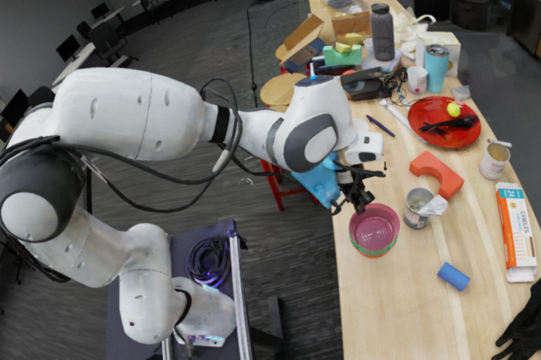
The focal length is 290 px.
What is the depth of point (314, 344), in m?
1.459
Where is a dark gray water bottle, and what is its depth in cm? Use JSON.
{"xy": [379, 15], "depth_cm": 89.0}
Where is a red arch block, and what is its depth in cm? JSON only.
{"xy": [450, 181], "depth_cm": 72.0}
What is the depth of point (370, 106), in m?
1.006
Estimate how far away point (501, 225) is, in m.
0.641
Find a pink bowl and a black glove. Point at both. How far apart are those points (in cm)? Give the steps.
Pink bowl: at (359, 231), depth ≈ 69.9 cm
Black glove: at (534, 326), depth ≈ 45.3 cm
Gap in the image plane ≈ 44.3 cm
Depth gap = 69.9 - 45.3 = 24.6 cm
Straight-line distance = sqrt(gap in the image plane^2 + depth gap^2) = sqrt(44.3^2 + 24.6^2) = 50.7 cm
